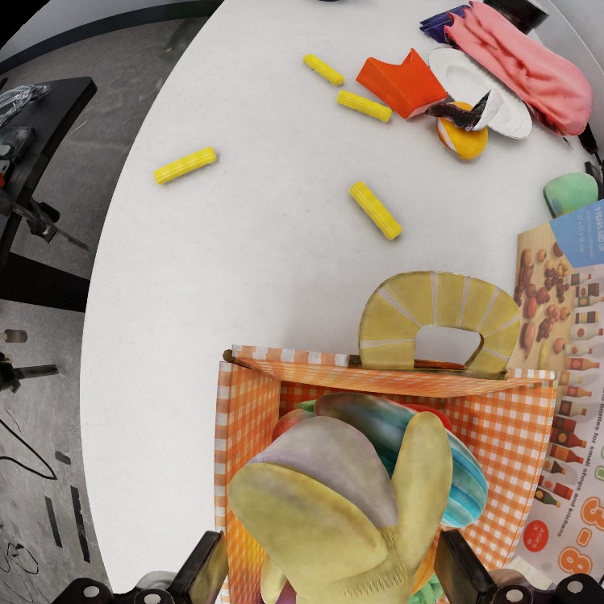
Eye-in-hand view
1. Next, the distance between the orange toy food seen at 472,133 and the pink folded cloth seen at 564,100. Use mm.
202 mm.
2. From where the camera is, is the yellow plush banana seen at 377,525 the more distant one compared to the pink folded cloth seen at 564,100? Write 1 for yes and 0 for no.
0
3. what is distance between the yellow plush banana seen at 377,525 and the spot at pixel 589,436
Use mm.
160 mm.
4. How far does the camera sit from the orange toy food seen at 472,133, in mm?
214 mm.
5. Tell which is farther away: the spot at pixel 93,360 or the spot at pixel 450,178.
The spot at pixel 450,178.
